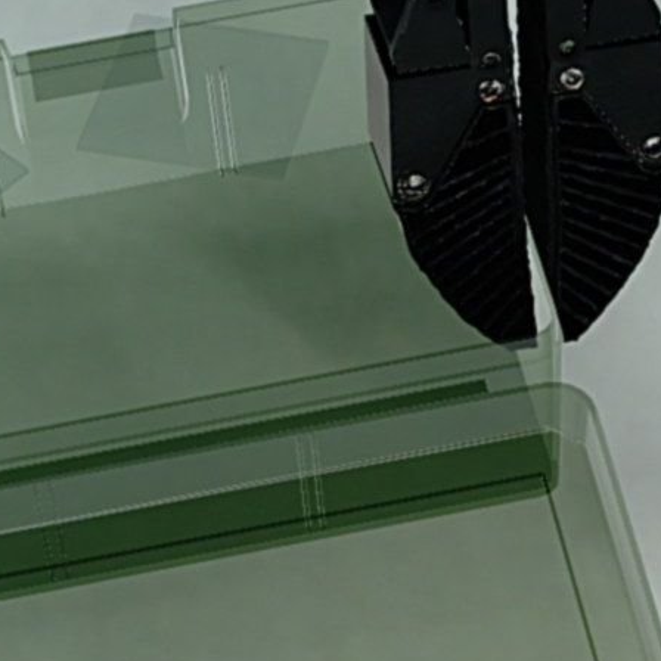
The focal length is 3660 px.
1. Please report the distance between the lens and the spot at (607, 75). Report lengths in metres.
Estimated at 0.716 metres.
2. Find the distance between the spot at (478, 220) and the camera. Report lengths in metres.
Roughly 0.732 metres from the viewpoint.
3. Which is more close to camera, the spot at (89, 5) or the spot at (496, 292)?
It's the spot at (496, 292).
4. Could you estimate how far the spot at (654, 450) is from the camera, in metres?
About 0.795 metres from the camera.
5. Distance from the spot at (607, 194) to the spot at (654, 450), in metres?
The distance is about 0.083 metres.
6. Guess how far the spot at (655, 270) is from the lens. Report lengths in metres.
It's about 0.831 metres away.
